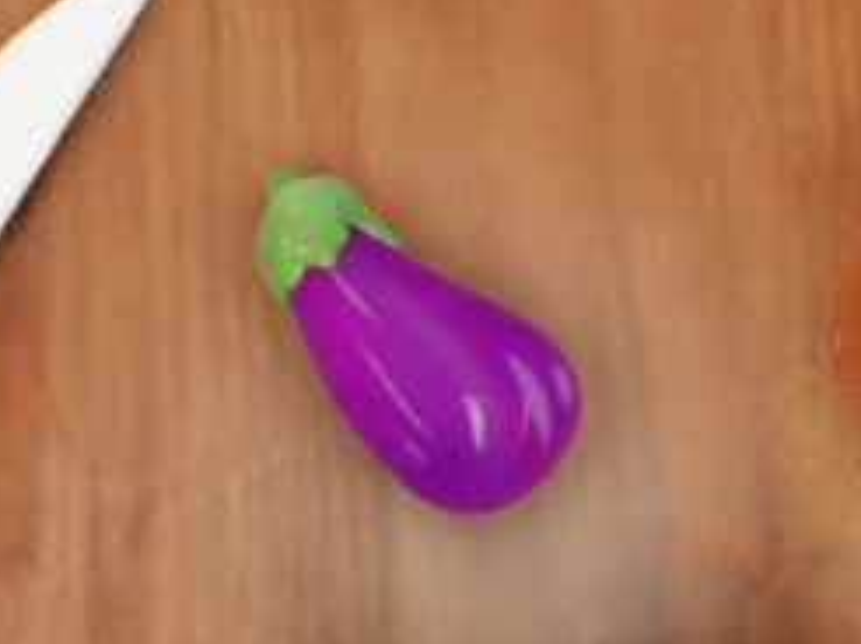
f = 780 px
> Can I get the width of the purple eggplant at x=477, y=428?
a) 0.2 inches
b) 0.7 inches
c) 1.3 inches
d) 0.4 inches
c)
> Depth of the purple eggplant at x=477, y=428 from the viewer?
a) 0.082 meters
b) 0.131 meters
b)
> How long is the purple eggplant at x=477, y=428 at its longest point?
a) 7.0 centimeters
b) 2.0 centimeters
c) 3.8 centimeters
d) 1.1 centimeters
a)
